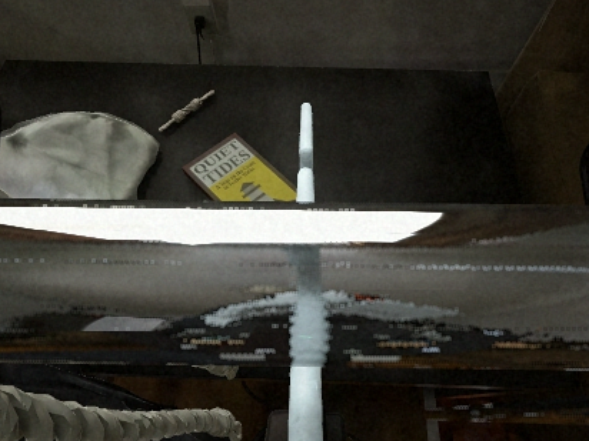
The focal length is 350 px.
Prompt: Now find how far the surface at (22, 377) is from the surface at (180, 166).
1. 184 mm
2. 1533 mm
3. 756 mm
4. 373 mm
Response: 4.

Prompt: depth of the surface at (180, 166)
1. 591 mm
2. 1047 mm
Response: 1.

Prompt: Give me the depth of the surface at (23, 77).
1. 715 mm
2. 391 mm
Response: 1.

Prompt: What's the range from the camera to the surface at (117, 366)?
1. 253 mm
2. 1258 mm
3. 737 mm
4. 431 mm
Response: 4.

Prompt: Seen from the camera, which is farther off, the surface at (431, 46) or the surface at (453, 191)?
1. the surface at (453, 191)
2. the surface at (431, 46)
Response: 2.

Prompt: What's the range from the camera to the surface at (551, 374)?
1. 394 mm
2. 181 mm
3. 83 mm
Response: 1.

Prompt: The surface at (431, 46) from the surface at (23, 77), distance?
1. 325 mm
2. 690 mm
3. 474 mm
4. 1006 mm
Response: 4.

